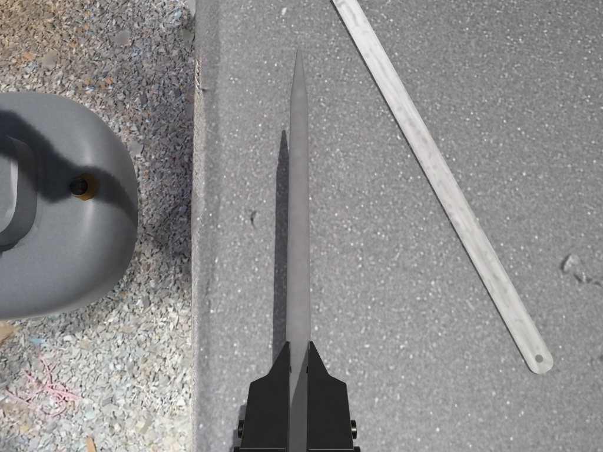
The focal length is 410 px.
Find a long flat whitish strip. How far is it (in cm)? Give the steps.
Position in the image: (430, 162)
Edges: (433, 189), (454, 177)
Size in the image = √((454 - 433)² + (189 - 177)²) = 24 px
Actual size ≈ 1.4 cm
Distance = focal length · actual size / size in the image = 410 · 1.4 / 24 = 23.9 cm
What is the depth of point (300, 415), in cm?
15.8
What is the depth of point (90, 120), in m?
1.003
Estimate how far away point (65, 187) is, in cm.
94.3
